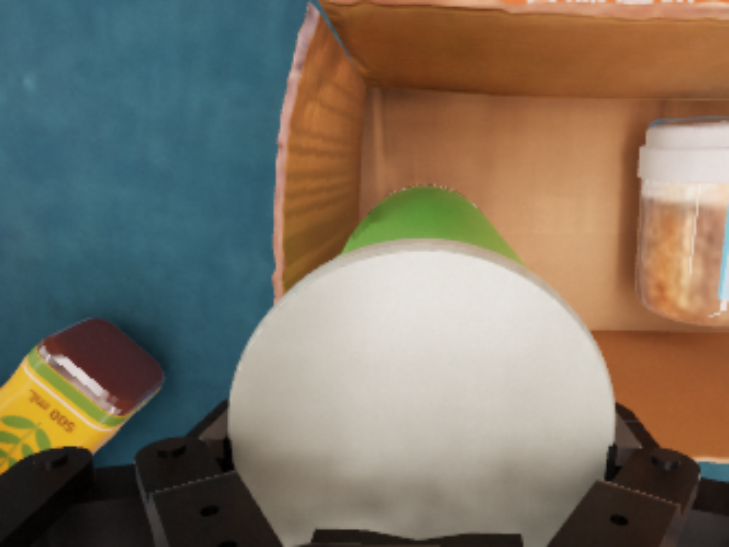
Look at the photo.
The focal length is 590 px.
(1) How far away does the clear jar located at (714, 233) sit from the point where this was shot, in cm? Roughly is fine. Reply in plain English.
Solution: The range from the camera to the clear jar located at (714, 233) is 24cm.
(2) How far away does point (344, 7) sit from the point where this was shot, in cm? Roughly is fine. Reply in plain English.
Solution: The range from the camera to point (344, 7) is 18cm.
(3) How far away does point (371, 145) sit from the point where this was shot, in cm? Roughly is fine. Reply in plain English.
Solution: The range from the camera to point (371, 145) is 32cm.
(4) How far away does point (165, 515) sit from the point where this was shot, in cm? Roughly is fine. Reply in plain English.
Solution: The range from the camera to point (165, 515) is 8cm.
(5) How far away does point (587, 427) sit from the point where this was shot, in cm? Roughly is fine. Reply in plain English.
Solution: The range from the camera to point (587, 427) is 11cm.
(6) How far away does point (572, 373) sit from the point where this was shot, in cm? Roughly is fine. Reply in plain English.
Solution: The range from the camera to point (572, 373) is 11cm.
